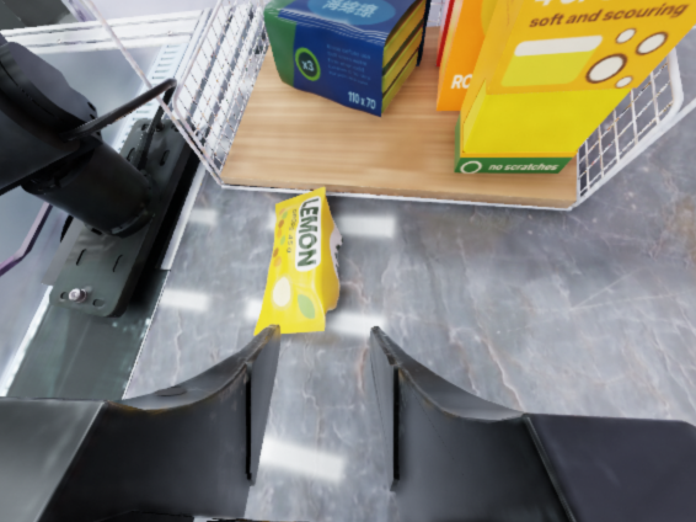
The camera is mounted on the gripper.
Looking down the gripper's axis, the fingertips are behind the yellow packet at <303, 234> by 8.3 cm.
The left/right displacement of the yellow packet relative to the tool tip is 1.9 cm left.
Considering the white wire shelf rack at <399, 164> and point <242, 91>, the one nearest the gripper tips turns out to be the white wire shelf rack.
